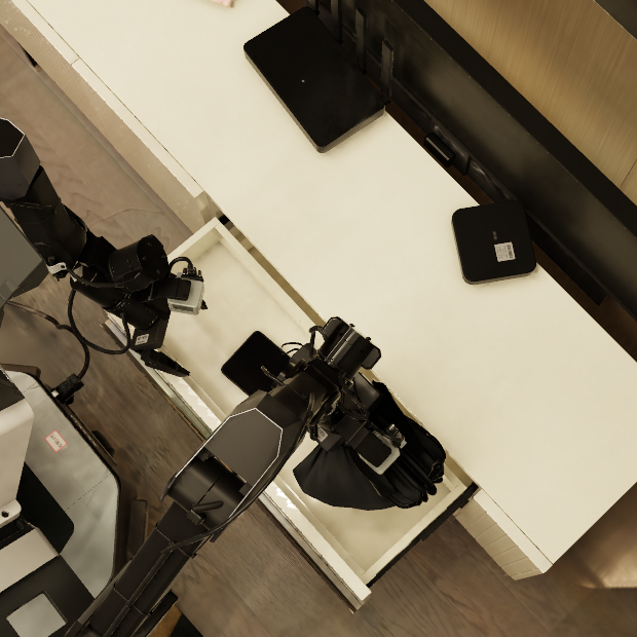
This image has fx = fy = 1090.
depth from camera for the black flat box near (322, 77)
5.4 ft
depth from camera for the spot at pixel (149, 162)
5.8 ft
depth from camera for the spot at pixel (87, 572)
5.5 ft
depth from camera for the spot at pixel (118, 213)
6.9 ft
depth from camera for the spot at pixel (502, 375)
5.1 ft
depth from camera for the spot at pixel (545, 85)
4.5 ft
